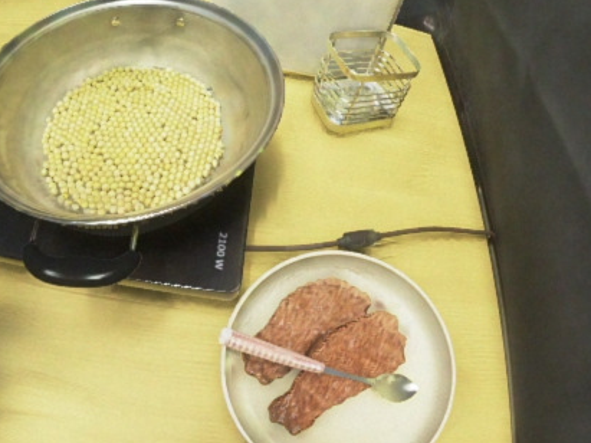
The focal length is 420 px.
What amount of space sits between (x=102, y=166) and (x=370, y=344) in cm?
29.3

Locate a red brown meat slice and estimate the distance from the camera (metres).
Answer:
(315,311), 0.372 metres

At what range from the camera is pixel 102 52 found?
1.314 ft

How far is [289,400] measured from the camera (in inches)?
12.79

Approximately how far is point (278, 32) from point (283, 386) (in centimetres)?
39.6

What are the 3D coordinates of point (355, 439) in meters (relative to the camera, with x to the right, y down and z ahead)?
(0.053, 0.191, 0.330)

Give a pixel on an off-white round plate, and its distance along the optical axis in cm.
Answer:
[354,427], 33.5 cm

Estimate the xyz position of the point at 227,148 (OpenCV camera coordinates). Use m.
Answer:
(-0.064, -0.069, 0.386)

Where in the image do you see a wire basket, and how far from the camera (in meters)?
(364, 87), 0.544 meters

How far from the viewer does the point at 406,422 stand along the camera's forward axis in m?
0.34

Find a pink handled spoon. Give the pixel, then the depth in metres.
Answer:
(390, 389), 0.355 metres

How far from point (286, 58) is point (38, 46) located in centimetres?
30.2

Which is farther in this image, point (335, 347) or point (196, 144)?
point (196, 144)

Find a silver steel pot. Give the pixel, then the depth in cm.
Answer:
(53, 64), 36.6 cm

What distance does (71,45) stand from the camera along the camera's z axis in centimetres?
37.1

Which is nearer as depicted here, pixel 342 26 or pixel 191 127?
pixel 191 127

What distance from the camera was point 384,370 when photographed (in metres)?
0.36

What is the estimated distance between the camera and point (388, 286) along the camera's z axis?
0.40 m

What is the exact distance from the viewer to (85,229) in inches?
11.16

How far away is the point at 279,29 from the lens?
1.540 feet

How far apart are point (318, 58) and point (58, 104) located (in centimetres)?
31.8
